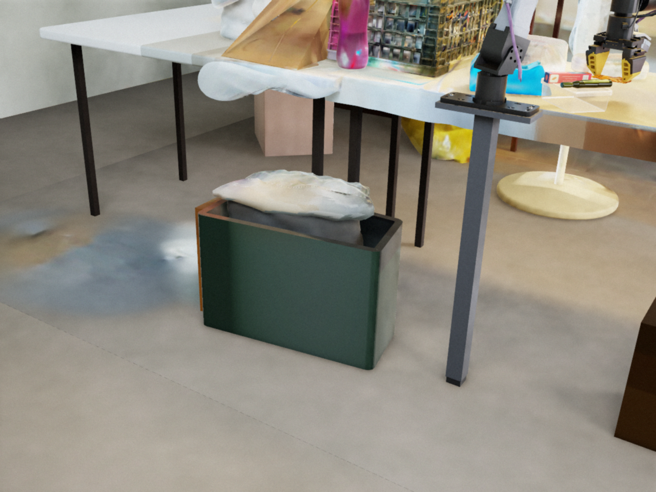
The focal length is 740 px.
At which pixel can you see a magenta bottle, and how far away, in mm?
(356,16), 1897 mm

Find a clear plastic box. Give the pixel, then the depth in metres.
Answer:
(600,103), 1.616 metres

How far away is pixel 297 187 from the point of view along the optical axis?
1903mm

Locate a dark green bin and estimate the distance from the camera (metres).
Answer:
(249, 291), 1.956 metres

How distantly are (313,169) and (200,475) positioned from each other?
928 millimetres

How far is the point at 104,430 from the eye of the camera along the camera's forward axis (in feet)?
5.443

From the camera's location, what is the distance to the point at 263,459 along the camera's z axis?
62.53 inches

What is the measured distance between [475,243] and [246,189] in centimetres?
60.5

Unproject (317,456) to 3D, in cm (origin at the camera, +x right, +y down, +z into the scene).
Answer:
(-2.3, 45.3, 160.2)

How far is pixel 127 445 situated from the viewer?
5.303ft

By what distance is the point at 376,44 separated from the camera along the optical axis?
1.975m

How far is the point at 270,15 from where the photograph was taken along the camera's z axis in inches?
81.89

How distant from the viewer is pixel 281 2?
6.661 ft

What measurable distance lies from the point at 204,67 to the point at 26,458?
1.112 metres

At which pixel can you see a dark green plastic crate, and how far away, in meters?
(436, 63), 1.884 meters

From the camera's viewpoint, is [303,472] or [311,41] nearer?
[303,472]

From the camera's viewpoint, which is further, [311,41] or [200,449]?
[311,41]

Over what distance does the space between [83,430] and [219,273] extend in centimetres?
52.9

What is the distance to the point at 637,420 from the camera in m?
1.641

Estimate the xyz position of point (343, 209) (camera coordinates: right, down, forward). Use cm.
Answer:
(3.7, -8.9, 183.6)
